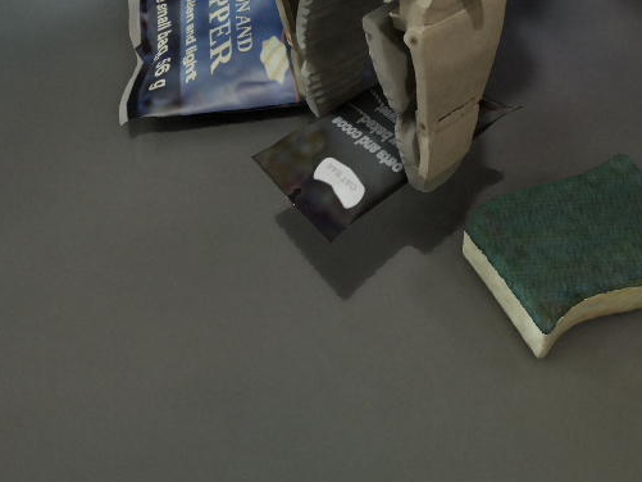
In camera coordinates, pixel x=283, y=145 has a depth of 12.5 inches.
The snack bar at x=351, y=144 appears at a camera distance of 12.2 inches.
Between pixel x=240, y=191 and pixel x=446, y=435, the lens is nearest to pixel x=446, y=435.
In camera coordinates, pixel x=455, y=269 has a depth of 14.0 inches.
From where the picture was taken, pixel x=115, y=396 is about 12.9 inches away.
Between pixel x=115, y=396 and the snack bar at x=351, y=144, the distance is 6.5 inches.
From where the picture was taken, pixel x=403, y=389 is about 12.7 inches away.
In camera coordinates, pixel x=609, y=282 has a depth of 12.4 inches.
